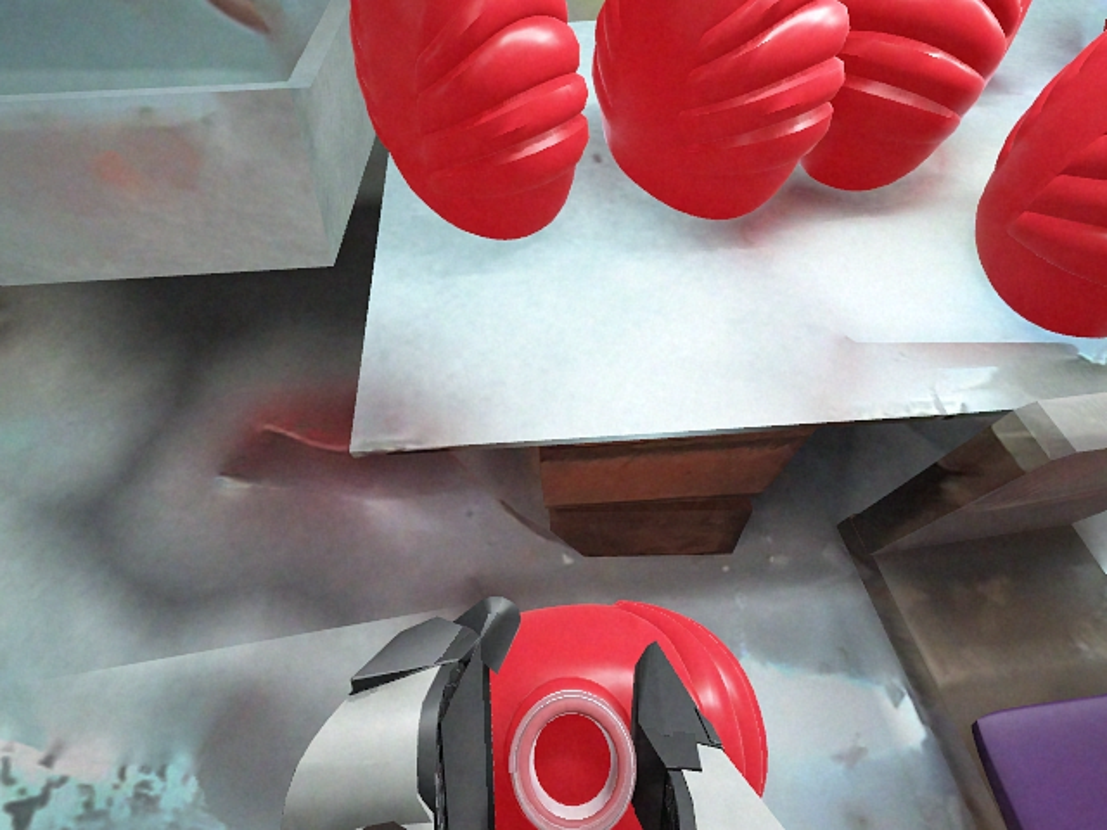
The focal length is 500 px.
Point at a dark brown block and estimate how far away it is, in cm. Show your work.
Location: (720, 529)
Opposite edges: (558, 536), (745, 525)
Span in pixels = sqrt((745 - 558)**2 + (536 - 525)**2) = 187 px
Actual span ~ 10.3 cm
Distance from the camera = focal length * actual span / span in pixels = 500 * 10.3 / 187 = 27.5 cm
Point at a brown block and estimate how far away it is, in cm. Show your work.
Location: (659, 457)
Opposite edges: (541, 478), (788, 462)
Span in pixels = sqrt((788 - 541)**2 + (478 - 462)**2) = 248 px
Actual span ~ 11.8 cm
Distance from the camera = focal length * actual span / span in pixels = 500 * 11.8 / 248 = 23.8 cm
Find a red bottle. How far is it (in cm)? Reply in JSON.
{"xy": [495, 149], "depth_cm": 21.2}
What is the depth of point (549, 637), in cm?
14.3
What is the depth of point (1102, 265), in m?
0.194
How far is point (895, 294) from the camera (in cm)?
25.1
